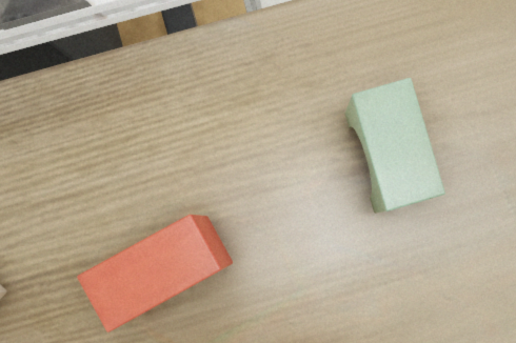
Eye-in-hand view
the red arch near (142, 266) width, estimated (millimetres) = 30
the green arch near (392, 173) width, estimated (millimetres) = 31
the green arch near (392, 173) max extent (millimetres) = 59
